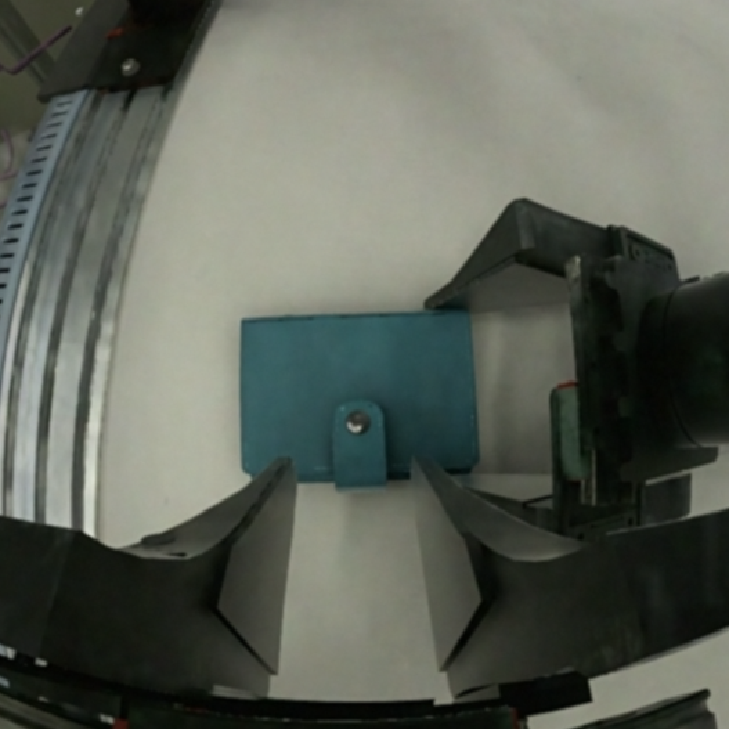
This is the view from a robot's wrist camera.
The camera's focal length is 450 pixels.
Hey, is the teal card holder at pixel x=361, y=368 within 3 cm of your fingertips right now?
No
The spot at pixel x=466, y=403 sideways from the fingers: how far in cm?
5.0 cm to the right
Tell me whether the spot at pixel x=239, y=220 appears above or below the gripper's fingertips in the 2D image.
Above
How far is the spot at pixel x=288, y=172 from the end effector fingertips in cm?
17.0 cm
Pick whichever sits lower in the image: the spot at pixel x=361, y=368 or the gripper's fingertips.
The gripper's fingertips
